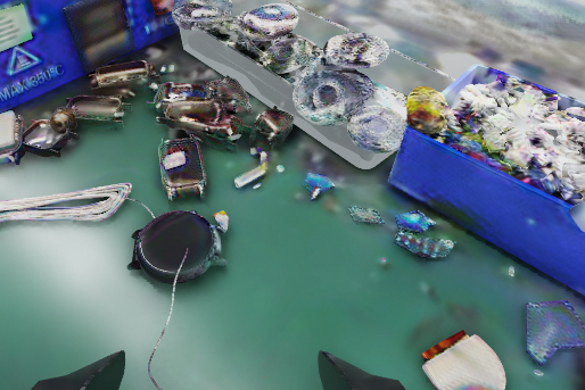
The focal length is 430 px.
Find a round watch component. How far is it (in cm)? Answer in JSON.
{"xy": [346, 51], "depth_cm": 32.9}
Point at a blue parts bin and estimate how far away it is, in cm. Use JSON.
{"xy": [528, 237], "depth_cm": 23.1}
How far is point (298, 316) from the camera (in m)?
0.219
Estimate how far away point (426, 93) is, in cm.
26.3
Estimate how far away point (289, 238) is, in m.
0.254
